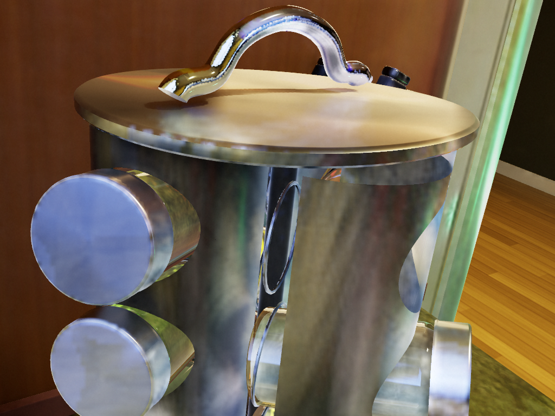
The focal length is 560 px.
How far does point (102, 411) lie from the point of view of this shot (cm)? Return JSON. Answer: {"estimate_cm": 21.0}
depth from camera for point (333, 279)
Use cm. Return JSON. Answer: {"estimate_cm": 18.3}
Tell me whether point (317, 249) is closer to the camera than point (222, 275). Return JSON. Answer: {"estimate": true}
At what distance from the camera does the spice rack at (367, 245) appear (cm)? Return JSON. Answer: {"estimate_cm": 17.8}
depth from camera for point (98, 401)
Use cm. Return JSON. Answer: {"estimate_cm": 20.9}
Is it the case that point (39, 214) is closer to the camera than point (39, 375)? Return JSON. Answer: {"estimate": true}
